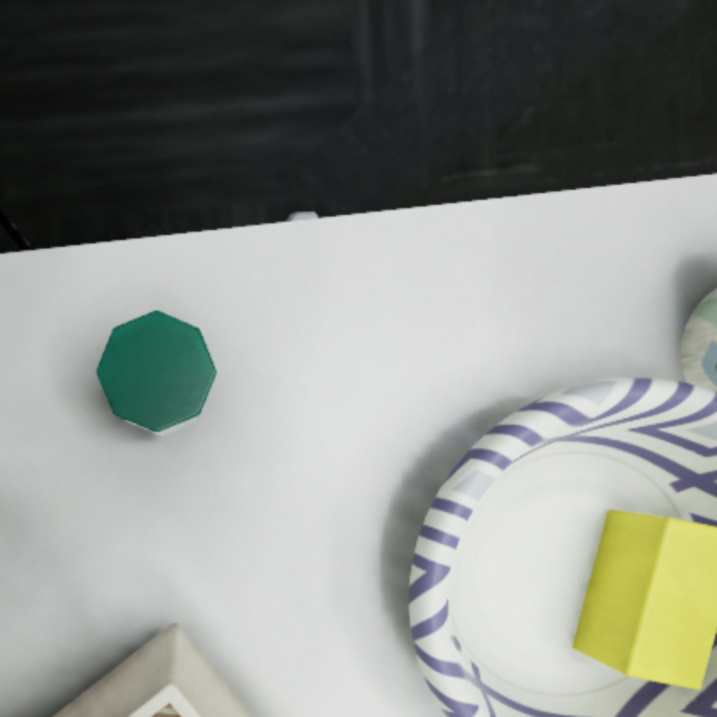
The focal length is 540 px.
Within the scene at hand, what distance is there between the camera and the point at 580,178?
120.1cm

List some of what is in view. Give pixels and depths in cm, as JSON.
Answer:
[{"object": "yellow block", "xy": [642, 608], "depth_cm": 21.9}]

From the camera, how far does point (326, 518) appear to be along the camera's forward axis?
0.220 m

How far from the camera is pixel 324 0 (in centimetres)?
110.9

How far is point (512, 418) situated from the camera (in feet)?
0.693

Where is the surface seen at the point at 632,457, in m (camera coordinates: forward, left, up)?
(0.255, -0.097, -0.047)

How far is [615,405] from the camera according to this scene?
218 mm

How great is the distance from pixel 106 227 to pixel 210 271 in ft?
2.697

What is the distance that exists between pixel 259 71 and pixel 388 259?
0.936 m

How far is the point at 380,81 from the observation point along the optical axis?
1117 millimetres

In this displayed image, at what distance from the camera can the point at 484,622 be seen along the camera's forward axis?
23.1 centimetres

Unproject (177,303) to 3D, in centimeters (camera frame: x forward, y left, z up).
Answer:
(21.6, 7.7, 2.0)

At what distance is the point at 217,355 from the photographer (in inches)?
8.55
